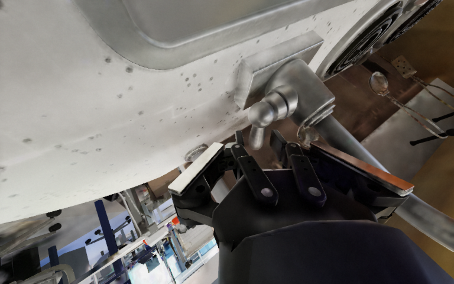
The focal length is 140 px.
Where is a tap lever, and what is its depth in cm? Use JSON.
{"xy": [266, 116], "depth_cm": 11.6}
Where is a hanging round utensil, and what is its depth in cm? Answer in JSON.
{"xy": [378, 80], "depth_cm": 26.2}
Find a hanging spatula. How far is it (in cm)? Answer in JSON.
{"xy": [407, 74], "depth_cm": 27.7}
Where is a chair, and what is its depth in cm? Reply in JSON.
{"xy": [8, 246], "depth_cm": 94.0}
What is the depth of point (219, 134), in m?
0.223
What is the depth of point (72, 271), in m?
1.023
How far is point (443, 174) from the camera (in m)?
0.199
